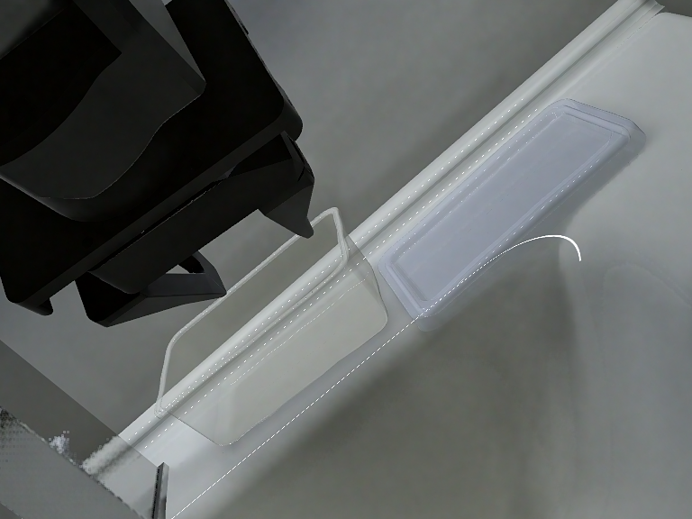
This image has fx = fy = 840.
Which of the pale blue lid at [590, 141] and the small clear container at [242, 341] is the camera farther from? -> The small clear container
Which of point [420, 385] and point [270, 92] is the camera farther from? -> Point [420, 385]
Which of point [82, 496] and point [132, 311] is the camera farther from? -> Point [82, 496]
